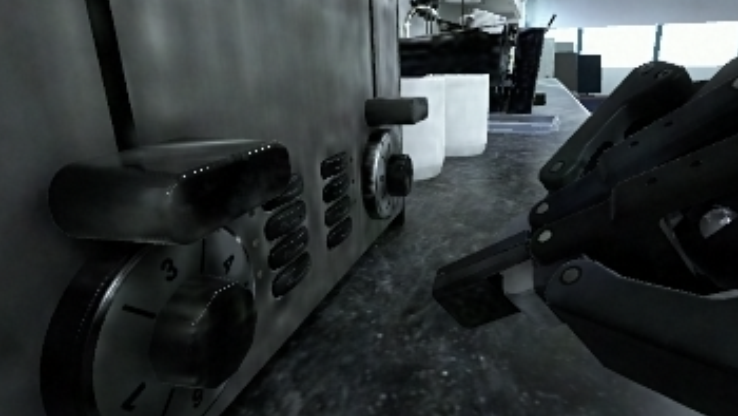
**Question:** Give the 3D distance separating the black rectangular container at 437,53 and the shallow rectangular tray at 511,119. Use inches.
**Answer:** Approximately 7.7 inches.

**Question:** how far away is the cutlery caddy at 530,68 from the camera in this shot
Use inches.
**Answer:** The depth is 28.5 inches.

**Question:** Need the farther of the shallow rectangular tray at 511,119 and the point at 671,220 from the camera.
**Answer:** The shallow rectangular tray at 511,119 is deeper.

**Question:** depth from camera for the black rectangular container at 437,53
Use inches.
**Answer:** Roughly 31.0 inches from the viewpoint.

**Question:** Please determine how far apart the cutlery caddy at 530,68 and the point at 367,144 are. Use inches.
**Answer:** Roughly 25.3 inches in a straight line.

